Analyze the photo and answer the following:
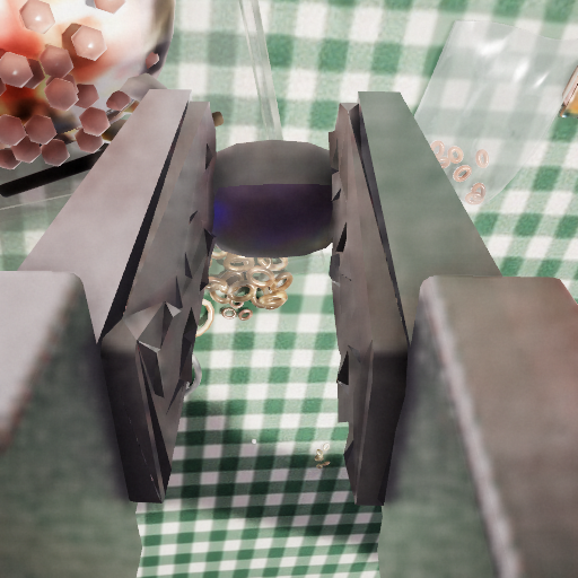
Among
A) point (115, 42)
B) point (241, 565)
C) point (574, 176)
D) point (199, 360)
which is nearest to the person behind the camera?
point (115, 42)

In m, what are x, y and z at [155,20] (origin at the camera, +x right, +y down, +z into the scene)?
(-0.021, -0.042, 0.101)

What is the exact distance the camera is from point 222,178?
6.7 cm

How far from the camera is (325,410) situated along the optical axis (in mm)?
252

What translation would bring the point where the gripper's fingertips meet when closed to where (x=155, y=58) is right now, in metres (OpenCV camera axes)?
(-0.020, -0.024, 0.034)

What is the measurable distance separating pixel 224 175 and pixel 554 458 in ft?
0.16

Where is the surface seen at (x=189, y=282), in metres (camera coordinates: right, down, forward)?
(-0.008, -0.001, 0.053)

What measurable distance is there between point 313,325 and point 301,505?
0.342ft

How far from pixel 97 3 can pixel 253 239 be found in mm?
45

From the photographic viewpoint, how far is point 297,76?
172 millimetres

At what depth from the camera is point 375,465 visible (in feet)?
0.14

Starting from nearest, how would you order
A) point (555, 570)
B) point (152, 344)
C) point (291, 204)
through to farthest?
point (555, 570), point (152, 344), point (291, 204)

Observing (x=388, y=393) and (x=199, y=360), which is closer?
(x=388, y=393)

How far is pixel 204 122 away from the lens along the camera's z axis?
0.06 meters

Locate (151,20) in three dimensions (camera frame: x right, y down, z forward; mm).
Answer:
(-21, -42, 101)

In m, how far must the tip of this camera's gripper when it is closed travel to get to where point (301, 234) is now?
0.009

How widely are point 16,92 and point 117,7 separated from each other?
2.2 centimetres

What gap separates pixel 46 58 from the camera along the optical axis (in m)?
0.09

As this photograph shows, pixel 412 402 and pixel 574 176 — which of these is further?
pixel 574 176

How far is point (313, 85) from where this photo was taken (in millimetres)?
174

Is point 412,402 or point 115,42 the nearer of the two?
point 412,402

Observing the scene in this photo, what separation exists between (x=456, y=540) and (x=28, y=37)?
0.09m

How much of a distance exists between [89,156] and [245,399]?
0.463 feet

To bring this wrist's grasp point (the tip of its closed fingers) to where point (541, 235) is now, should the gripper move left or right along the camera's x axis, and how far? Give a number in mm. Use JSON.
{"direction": "right", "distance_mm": 85}

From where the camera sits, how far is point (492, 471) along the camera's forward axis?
0.076 ft

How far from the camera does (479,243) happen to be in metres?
0.04

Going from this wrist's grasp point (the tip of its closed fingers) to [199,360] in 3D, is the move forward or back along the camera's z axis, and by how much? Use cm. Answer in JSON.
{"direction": "forward", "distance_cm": 15.7}
